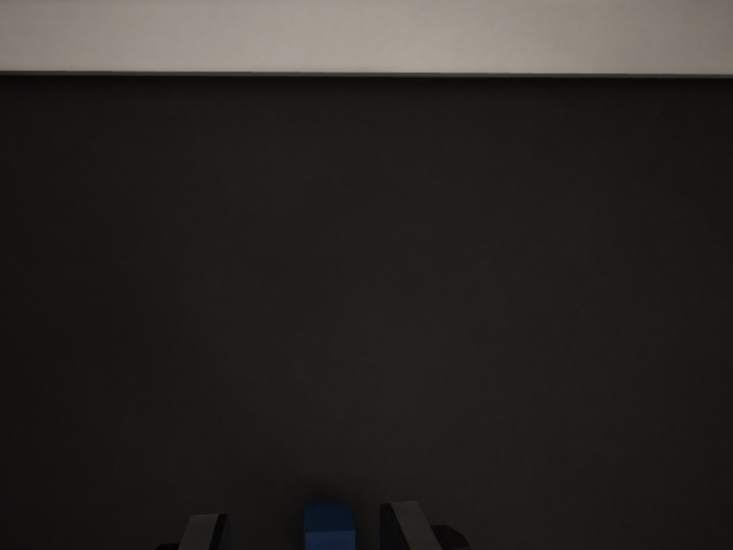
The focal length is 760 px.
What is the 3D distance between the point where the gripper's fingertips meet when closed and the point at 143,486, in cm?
8.0

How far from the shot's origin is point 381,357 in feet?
0.682

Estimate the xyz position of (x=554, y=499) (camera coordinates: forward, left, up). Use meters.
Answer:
(0.216, -0.054, -0.064)

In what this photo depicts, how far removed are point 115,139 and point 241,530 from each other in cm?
10.9

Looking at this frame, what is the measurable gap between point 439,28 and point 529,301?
0.253 feet

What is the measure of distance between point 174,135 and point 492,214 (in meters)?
0.087

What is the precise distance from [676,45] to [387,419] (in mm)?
128

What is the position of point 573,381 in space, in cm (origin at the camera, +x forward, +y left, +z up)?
(21.4, -5.8, -3.0)

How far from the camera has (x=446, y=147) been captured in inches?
8.10

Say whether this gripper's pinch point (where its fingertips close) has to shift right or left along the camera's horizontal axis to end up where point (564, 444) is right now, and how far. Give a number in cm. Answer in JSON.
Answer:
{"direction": "right", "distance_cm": 6.7}

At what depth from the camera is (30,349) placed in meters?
0.198

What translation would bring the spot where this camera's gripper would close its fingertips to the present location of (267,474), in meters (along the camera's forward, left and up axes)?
(0.067, 0.016, 0.001)

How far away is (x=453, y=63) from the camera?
7.81 inches

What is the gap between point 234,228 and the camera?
20.1cm

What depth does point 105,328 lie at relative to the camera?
7.85 inches

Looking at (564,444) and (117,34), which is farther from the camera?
(564,444)

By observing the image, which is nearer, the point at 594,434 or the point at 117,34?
the point at 117,34

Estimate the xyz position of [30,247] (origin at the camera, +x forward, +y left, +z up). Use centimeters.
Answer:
(19.6, 8.6, 0.7)

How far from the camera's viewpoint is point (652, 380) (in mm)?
217

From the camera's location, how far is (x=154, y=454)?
0.203 metres

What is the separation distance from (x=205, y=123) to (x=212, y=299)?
0.046 m

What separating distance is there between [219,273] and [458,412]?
7.6 cm

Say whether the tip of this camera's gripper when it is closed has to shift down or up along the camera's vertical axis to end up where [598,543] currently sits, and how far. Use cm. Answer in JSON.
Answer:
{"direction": "down", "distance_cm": 2.3}

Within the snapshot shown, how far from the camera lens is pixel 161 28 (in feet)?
0.623

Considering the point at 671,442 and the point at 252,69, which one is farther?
the point at 671,442
